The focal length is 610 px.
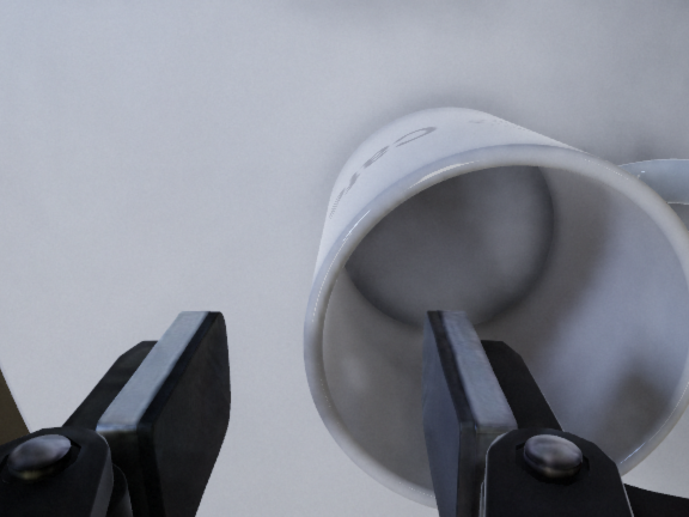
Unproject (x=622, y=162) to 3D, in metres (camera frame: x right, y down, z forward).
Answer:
(0.095, -0.033, 0.204)

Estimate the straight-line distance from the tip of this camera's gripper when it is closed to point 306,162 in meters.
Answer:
0.113

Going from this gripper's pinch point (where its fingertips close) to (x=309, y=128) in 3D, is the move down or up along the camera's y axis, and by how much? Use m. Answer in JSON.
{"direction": "up", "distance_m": 0.061}

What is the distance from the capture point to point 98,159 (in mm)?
208

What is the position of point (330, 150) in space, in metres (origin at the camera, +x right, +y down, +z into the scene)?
(-0.005, -0.037, 0.205)

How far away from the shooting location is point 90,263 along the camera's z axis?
21.9 centimetres

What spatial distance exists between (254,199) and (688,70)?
15.0cm

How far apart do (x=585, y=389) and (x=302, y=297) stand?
0.105 meters

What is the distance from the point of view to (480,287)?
0.212m

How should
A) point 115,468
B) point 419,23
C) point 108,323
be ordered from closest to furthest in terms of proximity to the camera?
point 115,468 < point 419,23 < point 108,323

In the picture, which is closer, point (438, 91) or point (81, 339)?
point (438, 91)

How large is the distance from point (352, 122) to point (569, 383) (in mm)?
106

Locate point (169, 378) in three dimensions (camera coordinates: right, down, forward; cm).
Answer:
(-2.2, 1.5, 7.7)

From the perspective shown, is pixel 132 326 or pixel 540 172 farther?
pixel 132 326

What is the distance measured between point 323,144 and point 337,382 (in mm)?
95

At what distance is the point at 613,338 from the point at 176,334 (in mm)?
112

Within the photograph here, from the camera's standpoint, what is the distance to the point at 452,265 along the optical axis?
0.688 feet

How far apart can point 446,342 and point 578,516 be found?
3.6 centimetres

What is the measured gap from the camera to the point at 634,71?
0.195m

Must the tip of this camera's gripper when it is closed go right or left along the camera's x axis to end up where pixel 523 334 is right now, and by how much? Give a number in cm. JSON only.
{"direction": "right", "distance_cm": 6.1}

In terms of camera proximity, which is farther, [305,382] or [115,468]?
[305,382]

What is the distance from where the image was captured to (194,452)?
8.3cm

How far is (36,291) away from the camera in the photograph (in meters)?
0.223

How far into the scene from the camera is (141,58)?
0.647ft

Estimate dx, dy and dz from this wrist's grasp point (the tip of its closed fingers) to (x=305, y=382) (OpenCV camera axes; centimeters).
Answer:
(-1.1, 3.0, 12.7)

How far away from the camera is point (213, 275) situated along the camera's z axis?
0.721 feet

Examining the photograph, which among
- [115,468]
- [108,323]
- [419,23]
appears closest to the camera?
[115,468]
